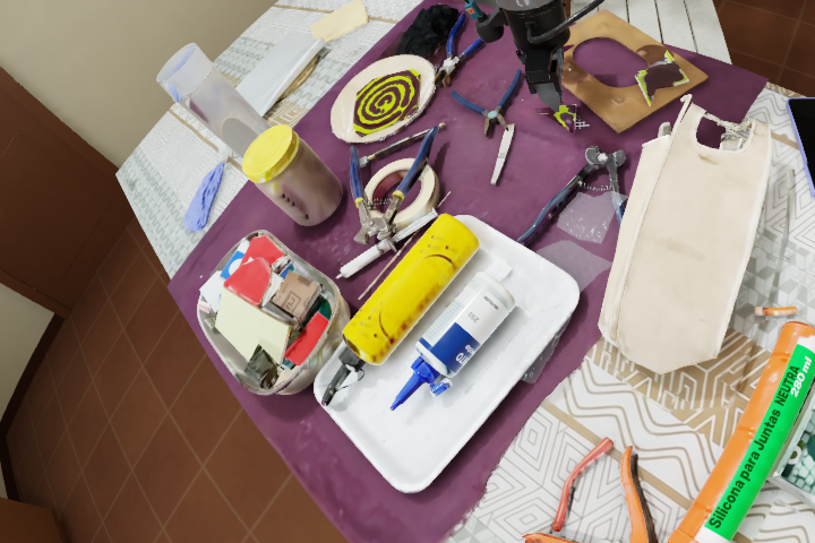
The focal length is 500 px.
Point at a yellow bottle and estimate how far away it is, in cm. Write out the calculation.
Location: (382, 330)
Edges: (356, 354), (464, 225)
Span in pixels = sqrt((464 - 356)^2 + (354 - 225)^2) = 168 px
Physical span ≈ 18.3 cm
Depth = focal length * physical span / span in pixels = 500 * 18.3 / 168 = 54.5 cm
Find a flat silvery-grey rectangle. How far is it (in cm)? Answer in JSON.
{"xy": [284, 67], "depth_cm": 95.8}
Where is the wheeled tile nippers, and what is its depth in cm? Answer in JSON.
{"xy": [594, 156], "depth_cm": 57.5}
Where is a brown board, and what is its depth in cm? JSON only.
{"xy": [575, 79], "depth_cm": 66.5}
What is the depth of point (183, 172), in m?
0.962
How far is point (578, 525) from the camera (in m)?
0.414
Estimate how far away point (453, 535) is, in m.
0.448
